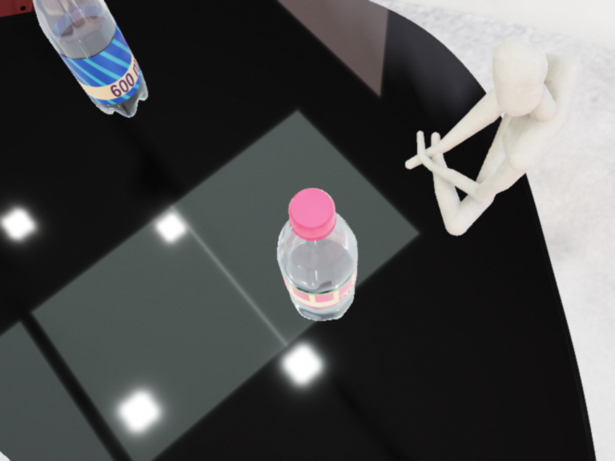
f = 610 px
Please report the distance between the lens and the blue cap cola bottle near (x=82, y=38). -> approximately 56.0cm
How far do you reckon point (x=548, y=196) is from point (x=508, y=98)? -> approximately 64.5cm
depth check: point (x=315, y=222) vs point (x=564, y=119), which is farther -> point (x=564, y=119)
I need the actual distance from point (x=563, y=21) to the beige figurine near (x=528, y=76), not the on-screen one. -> approximately 85.9cm
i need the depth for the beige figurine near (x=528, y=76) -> approximately 43.6cm
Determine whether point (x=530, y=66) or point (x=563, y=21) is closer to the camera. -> point (x=530, y=66)
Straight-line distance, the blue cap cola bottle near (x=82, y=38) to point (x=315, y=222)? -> approximately 32.0cm
